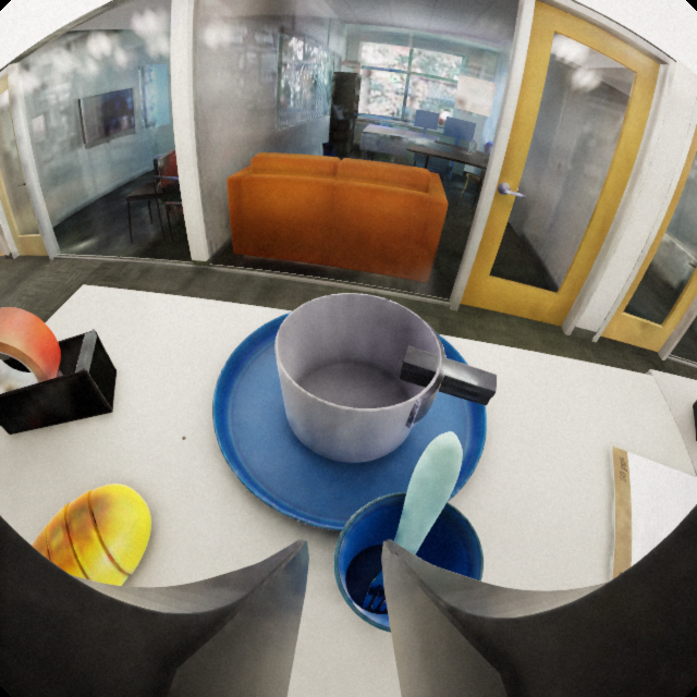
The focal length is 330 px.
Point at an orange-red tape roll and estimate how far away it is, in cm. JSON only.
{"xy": [66, 376], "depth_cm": 21.6}
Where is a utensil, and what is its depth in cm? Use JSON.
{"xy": [442, 462], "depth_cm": 14.3}
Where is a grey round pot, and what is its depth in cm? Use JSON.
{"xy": [356, 373], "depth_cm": 32.3}
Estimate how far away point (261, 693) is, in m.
0.039
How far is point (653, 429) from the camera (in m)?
0.295
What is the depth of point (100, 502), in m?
0.176
